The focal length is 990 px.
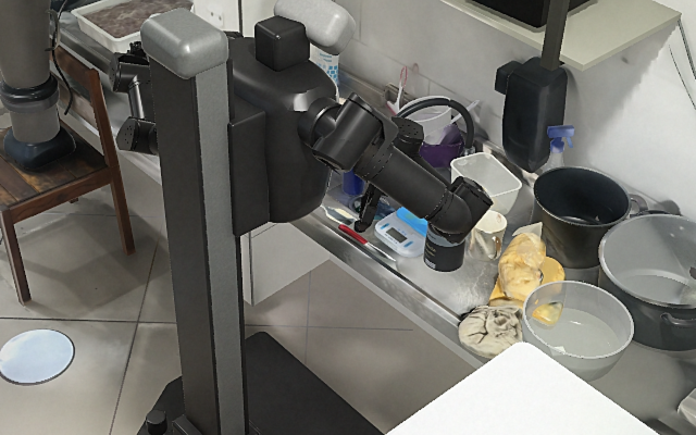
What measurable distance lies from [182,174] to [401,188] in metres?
0.435

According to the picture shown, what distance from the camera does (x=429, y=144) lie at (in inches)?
104.66

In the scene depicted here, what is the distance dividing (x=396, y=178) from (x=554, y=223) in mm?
556

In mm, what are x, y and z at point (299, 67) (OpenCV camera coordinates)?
(-97, -300, 1984)

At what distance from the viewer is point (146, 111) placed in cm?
242.2

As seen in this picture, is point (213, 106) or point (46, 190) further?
point (46, 190)

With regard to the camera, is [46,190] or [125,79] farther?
[46,190]

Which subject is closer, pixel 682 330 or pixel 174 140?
pixel 174 140

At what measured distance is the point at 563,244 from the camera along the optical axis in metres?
2.312

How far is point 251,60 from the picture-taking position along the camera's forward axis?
200.3 cm

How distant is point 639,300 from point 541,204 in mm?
344

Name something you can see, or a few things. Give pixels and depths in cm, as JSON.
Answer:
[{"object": "round flat disc", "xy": [54, 350], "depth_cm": 320.0}, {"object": "black tap spout", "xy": [447, 101], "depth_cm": 249.1}, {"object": "translucent plastic container", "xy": [578, 336], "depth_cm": 213.6}, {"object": "wooden chair", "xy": [82, 164], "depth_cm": 333.5}]

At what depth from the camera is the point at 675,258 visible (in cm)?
232.4

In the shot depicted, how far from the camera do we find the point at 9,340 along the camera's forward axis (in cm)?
322.9

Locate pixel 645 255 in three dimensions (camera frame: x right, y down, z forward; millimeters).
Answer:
(702, 89, 2336)

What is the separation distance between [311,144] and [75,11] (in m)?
1.603

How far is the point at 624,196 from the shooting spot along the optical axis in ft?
7.750

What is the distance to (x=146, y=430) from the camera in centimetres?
260.0
